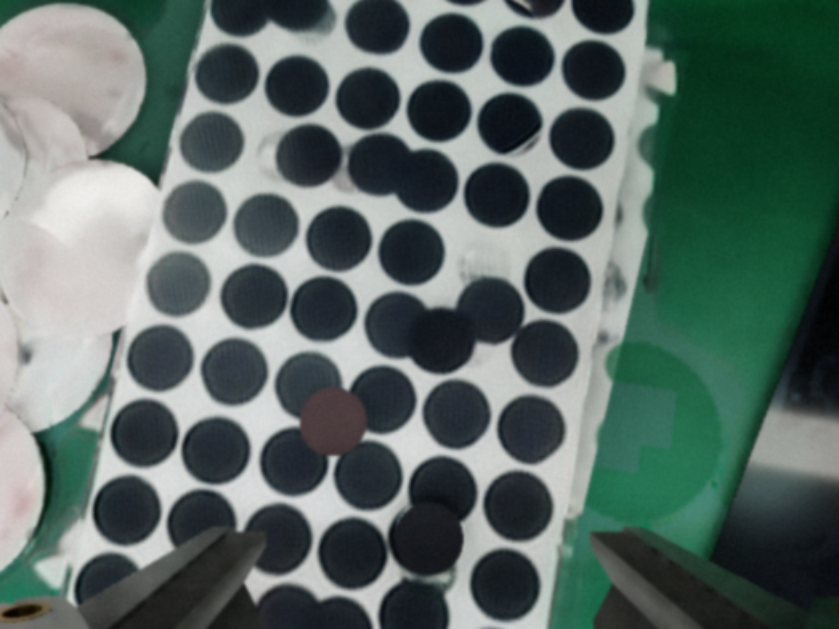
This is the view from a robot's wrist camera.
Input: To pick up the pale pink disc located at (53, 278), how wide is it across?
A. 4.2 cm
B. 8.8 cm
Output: A
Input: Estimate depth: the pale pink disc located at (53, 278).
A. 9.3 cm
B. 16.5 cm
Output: B
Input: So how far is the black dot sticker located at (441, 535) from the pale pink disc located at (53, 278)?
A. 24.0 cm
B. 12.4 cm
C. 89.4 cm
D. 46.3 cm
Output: B
